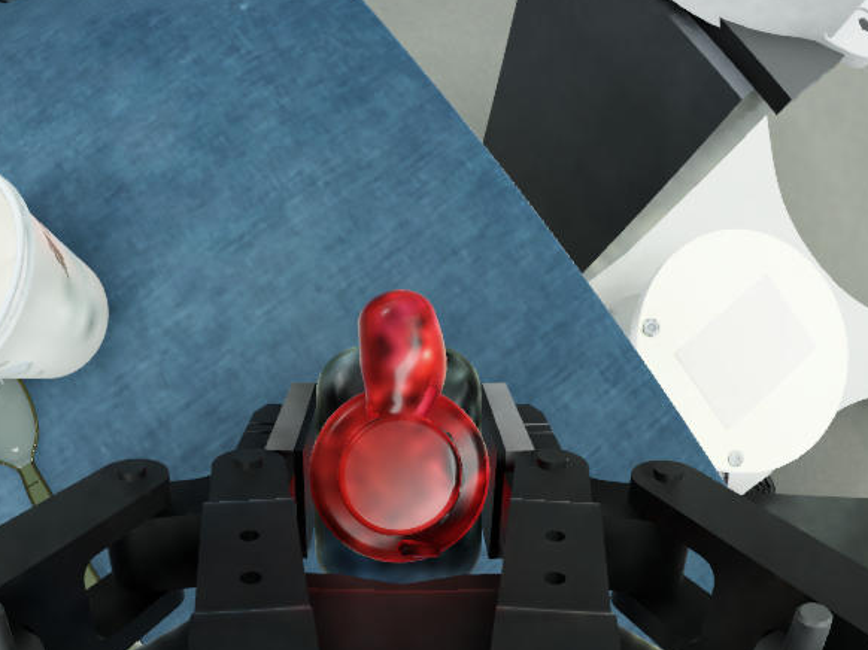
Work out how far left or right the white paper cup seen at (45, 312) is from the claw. left by 110 mm
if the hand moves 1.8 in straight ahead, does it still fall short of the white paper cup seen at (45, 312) yes
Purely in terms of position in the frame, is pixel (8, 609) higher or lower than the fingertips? lower
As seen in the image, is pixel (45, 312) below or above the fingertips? above
